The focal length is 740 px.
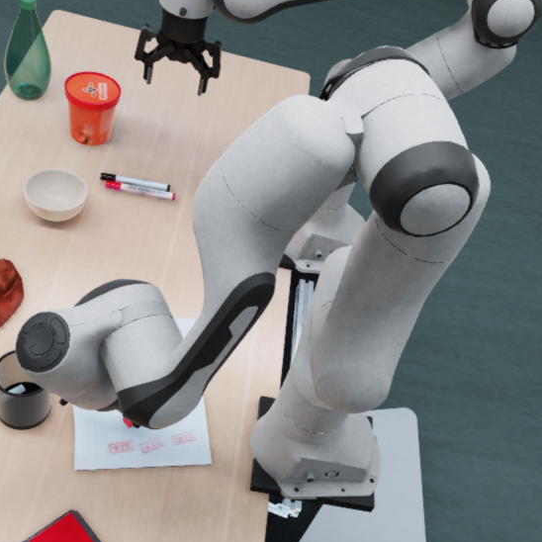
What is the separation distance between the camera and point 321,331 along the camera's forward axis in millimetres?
933

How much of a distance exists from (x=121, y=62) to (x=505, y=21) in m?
1.086

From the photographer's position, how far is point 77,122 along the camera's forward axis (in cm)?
159.5

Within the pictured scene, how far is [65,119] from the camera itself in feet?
5.527

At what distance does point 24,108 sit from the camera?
1676mm

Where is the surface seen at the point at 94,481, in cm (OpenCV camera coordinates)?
(-26.9, 32.0, 113.3)

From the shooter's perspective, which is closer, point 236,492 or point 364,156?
point 364,156

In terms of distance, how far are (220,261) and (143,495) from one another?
1.776ft

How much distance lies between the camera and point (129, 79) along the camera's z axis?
1841 millimetres

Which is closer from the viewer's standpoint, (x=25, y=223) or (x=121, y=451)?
(x=121, y=451)

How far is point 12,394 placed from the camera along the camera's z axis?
3.567ft

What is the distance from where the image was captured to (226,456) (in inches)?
47.70

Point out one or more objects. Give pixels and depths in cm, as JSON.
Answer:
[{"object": "white bowl", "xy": [58, 188], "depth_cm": 150.1}, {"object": "green bottle", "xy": [27, 72], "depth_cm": 162.4}, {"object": "orange canister", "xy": [99, 130], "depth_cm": 161.3}]

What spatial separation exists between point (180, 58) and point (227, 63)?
732 millimetres

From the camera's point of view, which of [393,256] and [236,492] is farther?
[236,492]

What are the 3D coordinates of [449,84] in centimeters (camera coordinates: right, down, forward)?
(29.5, -30.8, 122.5)

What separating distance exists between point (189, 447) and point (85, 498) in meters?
0.180

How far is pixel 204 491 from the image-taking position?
1162mm
